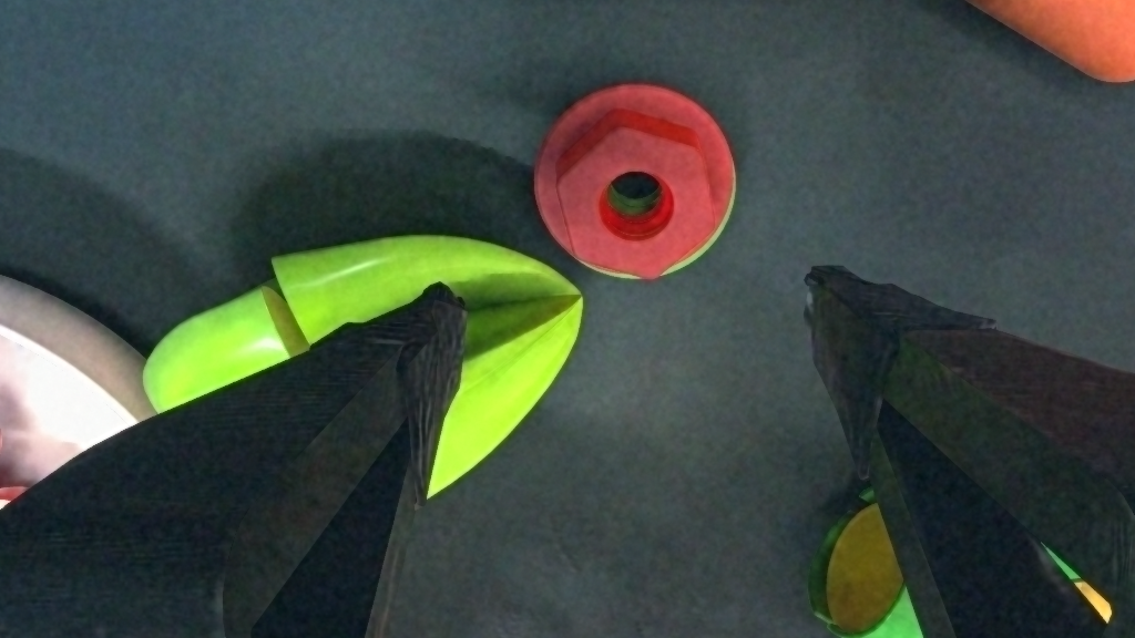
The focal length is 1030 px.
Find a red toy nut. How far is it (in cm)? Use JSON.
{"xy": [656, 141], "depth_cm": 16.4}
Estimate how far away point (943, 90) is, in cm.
18.6
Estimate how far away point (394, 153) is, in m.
0.194
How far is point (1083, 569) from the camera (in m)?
0.083
